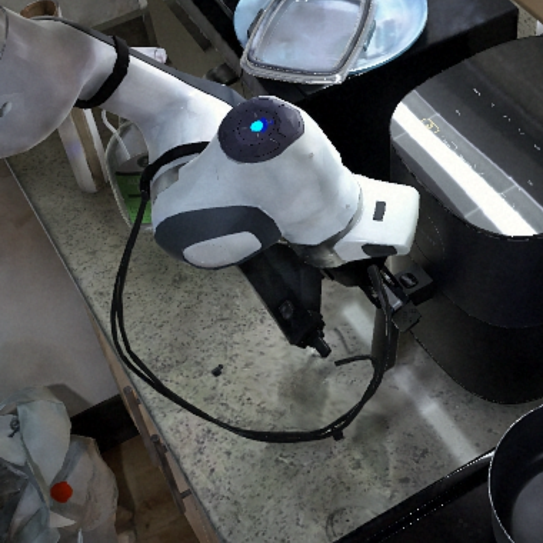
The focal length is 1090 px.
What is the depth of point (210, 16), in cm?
128.6
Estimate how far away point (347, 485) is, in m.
1.191
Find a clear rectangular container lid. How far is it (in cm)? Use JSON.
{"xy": [300, 25], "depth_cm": 124.9}
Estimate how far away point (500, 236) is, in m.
1.032
